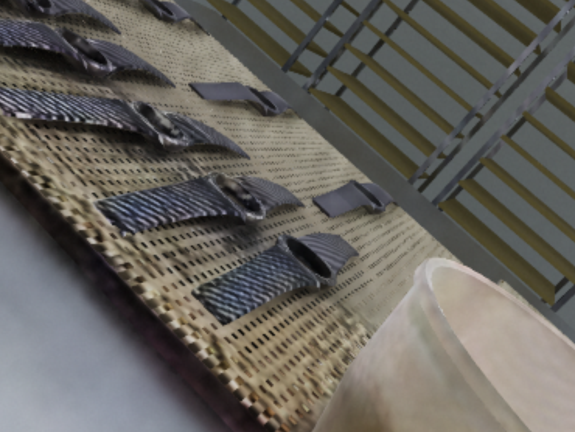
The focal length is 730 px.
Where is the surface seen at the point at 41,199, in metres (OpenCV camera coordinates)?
(-0.087, -0.006, 0.254)

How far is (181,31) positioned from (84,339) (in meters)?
0.496

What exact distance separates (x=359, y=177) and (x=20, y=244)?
472 millimetres

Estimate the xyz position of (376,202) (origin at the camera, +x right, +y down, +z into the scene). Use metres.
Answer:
(0.074, -0.011, 0.607)

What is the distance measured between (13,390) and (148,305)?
0.215 feet

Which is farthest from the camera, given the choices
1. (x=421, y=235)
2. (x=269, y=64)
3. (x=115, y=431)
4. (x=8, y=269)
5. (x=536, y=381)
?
(x=269, y=64)

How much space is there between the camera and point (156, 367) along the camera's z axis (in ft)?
0.772

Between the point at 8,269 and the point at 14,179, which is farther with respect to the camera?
the point at 14,179

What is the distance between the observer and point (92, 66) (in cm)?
39.1

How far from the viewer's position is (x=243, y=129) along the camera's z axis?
53.0 cm

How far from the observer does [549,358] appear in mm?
279

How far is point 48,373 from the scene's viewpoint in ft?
0.650

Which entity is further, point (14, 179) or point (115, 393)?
point (14, 179)

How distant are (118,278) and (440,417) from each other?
4.71 inches

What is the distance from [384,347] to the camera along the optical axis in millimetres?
207

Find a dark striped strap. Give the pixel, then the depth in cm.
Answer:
(285,257), 34.5 cm

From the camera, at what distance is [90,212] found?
27.3cm

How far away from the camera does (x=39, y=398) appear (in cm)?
18.8
